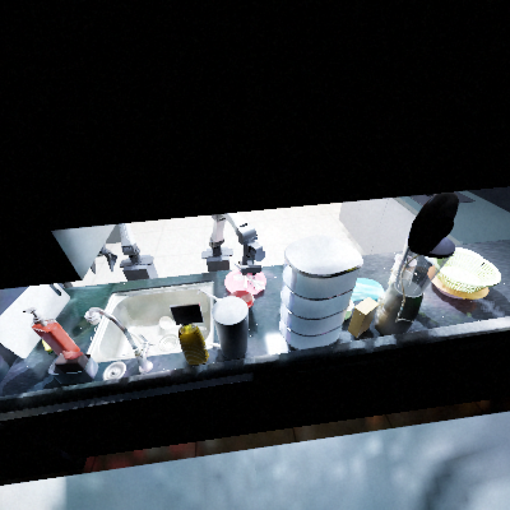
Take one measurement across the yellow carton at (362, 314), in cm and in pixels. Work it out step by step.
True size ≈ 17.4 cm
Endpoints: (354, 335), (370, 298)
Size in pixels = √((370 − 354)² + (335 − 298)²) = 40 px
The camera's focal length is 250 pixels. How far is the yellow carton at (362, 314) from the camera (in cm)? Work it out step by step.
Distance from the camera = focal length × true size ÷ size in pixels = 250 × 17.4 ÷ 40 = 108.8 cm
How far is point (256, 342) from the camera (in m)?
1.072
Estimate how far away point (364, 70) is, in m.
0.384
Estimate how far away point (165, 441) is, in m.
1.353
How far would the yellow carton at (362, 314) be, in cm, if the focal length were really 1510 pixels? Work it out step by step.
Distance from the camera = focal length × true size ÷ size in pixels = 1510 × 17.4 ÷ 40 = 656.8 cm
